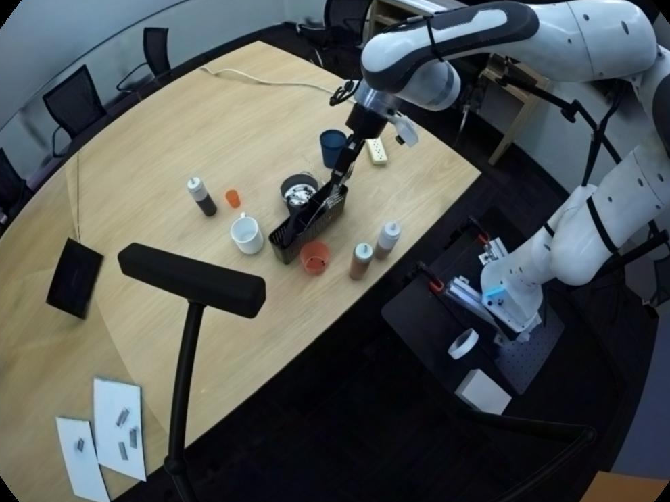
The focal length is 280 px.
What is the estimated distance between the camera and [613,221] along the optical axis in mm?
282

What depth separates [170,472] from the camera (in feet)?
0.623

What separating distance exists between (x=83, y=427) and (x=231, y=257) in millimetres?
804

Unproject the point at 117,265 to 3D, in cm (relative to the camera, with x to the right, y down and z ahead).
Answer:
(-74.3, 4.7, 74.8)

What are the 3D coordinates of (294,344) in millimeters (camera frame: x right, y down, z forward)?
(-105, 243, 686)

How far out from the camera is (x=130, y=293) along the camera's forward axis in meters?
0.713

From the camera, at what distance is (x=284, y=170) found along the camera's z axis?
913 millimetres

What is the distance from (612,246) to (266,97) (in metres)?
1.294

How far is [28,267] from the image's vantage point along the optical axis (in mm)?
711

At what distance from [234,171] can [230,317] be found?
50.6 cm

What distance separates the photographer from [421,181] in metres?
0.917

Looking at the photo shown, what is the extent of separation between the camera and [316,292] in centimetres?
74.6

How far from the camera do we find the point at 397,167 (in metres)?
0.937

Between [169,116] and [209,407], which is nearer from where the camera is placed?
[209,407]

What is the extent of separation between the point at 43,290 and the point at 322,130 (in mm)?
1341

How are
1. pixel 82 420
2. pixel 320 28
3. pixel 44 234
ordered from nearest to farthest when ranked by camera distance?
pixel 82 420
pixel 44 234
pixel 320 28

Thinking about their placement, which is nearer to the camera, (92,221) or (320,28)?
(92,221)

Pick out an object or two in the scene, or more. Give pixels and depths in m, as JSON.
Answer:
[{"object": "black tablet", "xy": [67, 289], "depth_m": 0.617}, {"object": "white mug", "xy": [239, 232], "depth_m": 0.768}, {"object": "white box", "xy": [475, 392], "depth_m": 0.594}]
